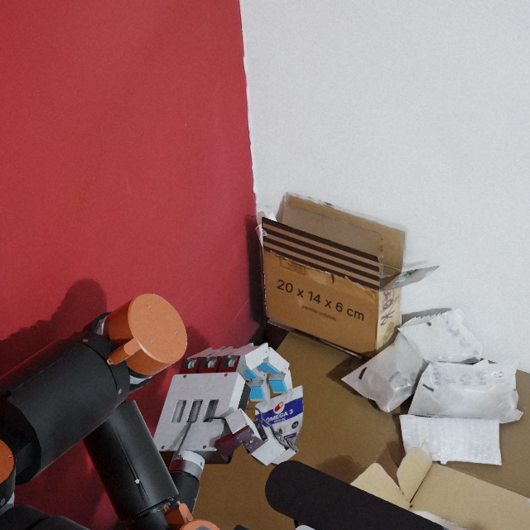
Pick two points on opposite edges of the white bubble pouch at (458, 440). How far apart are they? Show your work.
Physical size ≈ 14.0 cm
Endpoints: (402, 437), (499, 443)
Apparent size = √((499 - 402)² + (443 - 437)²) = 97 px
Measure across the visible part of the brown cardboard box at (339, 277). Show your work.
Physical size ≈ 23.1 cm
Endpoints: (262, 246), (401, 303)
Apparent size = √((401 - 262)² + (303 - 246)²) = 150 px
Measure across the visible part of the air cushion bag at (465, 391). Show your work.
Physical size ≈ 15.0 cm
Endpoints: (414, 395), (515, 389)
Apparent size = √((515 - 414)² + (395 - 389)²) = 101 px
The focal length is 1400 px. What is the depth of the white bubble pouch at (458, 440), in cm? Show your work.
Depth = focal length · physical size / apparent size = 1400 · 14.0 / 97 = 202.1 cm
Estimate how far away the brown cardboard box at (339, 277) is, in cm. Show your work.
Depth = focal length · physical size / apparent size = 1400 · 23.1 / 150 = 215.6 cm
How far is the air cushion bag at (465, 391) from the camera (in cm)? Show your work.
Depth = focal length · physical size / apparent size = 1400 · 15.0 / 101 = 207.9 cm
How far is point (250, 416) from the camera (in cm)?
211.3
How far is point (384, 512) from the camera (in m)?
1.078
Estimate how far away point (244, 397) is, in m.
1.796
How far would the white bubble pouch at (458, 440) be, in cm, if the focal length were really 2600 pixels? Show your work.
Depth = focal length · physical size / apparent size = 2600 · 14.0 / 97 = 375.3 cm
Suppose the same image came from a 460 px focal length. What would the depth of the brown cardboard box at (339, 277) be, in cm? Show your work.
Depth = focal length · physical size / apparent size = 460 · 23.1 / 150 = 70.8 cm
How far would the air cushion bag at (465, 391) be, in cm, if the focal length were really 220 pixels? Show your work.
Depth = focal length · physical size / apparent size = 220 · 15.0 / 101 = 32.7 cm
